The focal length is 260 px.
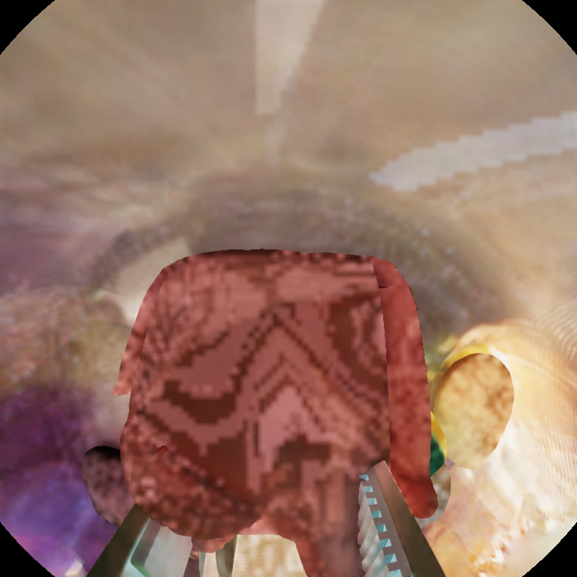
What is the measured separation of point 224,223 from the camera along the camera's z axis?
6.89 inches

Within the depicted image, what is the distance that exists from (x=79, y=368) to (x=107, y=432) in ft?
0.27

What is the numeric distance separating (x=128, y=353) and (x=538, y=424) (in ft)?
1.04

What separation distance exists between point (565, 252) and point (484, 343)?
14.0cm

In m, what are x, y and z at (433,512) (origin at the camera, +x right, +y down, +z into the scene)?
(0.046, 0.071, 0.049)

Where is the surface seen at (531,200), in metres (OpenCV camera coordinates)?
(0.087, -0.031, 0.058)

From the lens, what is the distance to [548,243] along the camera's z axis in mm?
69

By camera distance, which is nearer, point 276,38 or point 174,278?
point 276,38

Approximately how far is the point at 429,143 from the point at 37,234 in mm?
190

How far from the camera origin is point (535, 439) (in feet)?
0.44

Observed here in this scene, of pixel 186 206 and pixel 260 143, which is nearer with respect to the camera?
pixel 260 143

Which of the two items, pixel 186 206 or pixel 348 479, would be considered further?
pixel 186 206

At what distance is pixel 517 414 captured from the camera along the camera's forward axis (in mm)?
165

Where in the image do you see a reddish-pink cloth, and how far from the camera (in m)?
(264, 348), 0.058 m

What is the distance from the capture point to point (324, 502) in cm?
4.4

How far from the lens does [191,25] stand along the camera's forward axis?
0.03 metres

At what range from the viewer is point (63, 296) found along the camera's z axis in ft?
0.54

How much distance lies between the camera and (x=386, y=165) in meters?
0.09
